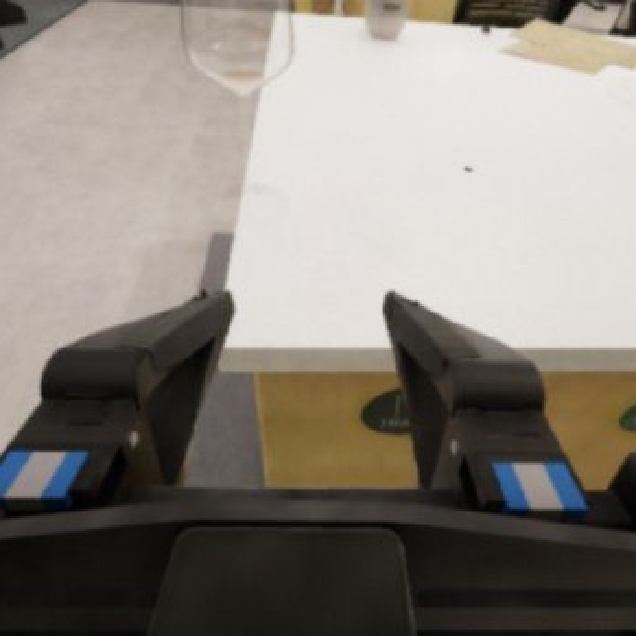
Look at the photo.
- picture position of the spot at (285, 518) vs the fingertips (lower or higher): lower
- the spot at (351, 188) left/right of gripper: right
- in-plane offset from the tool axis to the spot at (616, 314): 26 cm right and 12 cm down
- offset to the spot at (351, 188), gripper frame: 3 cm right, 6 cm down and 32 cm forward
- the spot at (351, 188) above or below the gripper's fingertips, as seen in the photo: above
